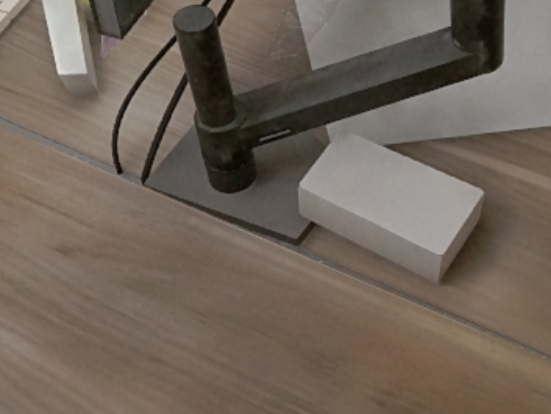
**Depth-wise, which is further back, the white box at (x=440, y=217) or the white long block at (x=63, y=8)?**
white long block

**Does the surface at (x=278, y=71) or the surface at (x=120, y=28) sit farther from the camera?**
surface at (x=278, y=71)

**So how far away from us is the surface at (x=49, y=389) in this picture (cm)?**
75.1

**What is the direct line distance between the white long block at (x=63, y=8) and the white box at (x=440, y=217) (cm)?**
50.7

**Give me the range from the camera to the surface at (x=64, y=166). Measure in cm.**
89.4

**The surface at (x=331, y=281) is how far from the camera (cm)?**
77.1

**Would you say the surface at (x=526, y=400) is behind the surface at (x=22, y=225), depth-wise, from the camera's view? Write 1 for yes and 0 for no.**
0

